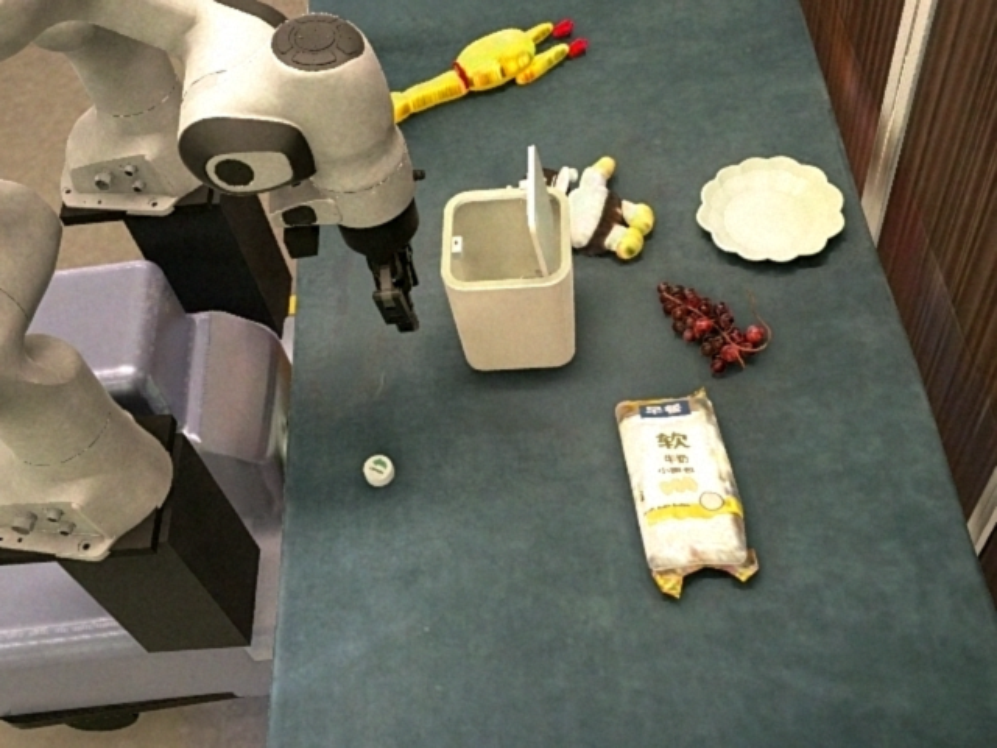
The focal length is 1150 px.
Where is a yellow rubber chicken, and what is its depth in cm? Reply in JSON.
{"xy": [503, 56], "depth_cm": 156.5}
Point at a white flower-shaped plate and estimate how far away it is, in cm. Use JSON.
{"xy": [781, 215], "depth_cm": 141.5}
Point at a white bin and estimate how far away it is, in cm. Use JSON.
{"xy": [510, 257], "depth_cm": 136.8}
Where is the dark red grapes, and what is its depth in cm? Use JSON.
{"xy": [714, 348], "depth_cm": 130.5}
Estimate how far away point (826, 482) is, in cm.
121.1
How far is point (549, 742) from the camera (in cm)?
109.3
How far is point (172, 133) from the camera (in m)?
1.479
